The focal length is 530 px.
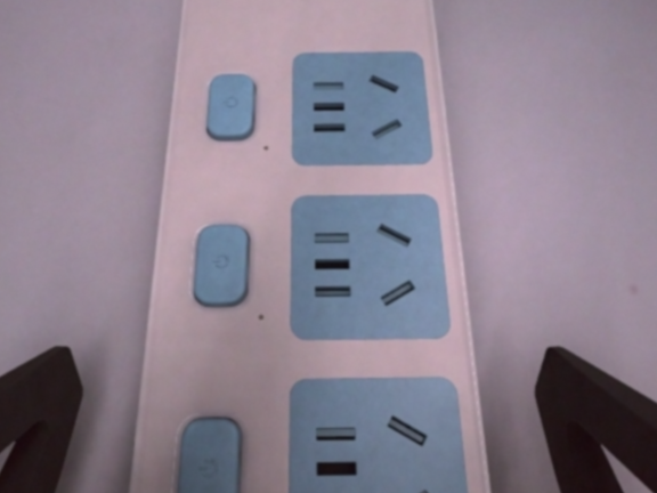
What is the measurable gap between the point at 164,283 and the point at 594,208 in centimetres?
12.2

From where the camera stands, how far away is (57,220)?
151 mm

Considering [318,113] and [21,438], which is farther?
[318,113]

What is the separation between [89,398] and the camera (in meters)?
0.134

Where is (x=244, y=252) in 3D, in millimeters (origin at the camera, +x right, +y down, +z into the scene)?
(-19, 1, 116)

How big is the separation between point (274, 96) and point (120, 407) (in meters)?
0.088

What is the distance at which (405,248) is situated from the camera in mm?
119

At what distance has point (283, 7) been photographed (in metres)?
0.143

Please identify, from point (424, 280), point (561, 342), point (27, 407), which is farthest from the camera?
point (561, 342)

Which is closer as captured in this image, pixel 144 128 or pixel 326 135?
pixel 326 135

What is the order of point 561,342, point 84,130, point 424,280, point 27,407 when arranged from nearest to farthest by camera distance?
point 27,407, point 424,280, point 561,342, point 84,130

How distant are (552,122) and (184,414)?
0.137m

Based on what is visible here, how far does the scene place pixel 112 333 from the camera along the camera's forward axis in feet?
0.459

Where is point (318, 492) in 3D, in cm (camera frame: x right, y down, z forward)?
(-0.2, 4.7, 10.1)

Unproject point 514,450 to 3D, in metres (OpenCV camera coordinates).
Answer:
(0.046, 0.050, 0.131)

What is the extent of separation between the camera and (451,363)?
0.360 feet

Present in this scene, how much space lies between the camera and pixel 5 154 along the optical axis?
0.159 m

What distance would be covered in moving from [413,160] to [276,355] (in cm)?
5.6

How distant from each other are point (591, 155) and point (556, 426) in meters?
0.091

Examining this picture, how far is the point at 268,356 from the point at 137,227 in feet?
0.216

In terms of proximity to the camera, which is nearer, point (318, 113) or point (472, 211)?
point (318, 113)

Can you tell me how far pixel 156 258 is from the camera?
0.117 m

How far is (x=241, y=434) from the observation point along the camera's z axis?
0.106m
